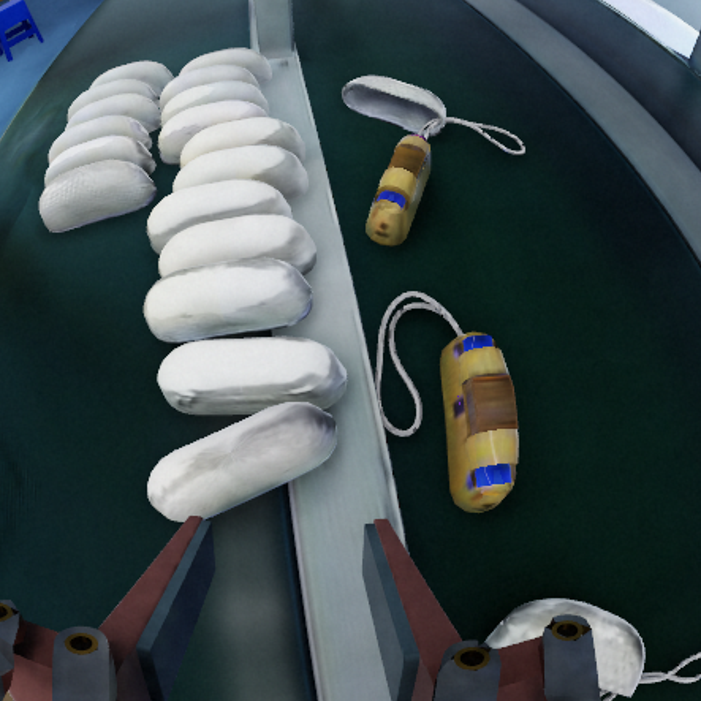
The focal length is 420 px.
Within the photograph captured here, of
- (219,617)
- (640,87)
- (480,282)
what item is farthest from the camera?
(640,87)

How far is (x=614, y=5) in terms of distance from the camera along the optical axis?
0.583 m

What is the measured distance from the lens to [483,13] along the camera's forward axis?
46.7 centimetres

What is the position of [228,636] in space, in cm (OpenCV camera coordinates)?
(-5.1, 14.0, 16.5)

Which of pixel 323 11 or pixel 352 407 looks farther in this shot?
pixel 323 11

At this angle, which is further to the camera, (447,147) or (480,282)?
(447,147)

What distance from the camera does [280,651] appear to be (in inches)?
6.47

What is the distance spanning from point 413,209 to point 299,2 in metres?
0.477

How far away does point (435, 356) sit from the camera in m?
0.239

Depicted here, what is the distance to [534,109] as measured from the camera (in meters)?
0.355

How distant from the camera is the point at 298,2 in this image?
469 mm

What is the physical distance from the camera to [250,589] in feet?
0.579

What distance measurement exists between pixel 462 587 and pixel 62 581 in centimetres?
20.0

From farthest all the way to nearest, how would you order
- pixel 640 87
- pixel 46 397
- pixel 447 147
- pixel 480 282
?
pixel 640 87 → pixel 447 147 → pixel 480 282 → pixel 46 397

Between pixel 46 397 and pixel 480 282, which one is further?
pixel 480 282

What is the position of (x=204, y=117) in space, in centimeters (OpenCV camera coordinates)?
(-10.8, -17.0, 26.5)

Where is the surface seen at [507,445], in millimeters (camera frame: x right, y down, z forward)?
(70, 45, 180)

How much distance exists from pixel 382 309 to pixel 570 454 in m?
0.142

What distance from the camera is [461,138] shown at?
32.6cm

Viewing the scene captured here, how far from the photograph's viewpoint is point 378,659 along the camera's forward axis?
165 mm

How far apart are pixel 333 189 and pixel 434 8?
1.475ft

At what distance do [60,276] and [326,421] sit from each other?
0.210 metres

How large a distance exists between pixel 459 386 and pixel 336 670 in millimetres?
152
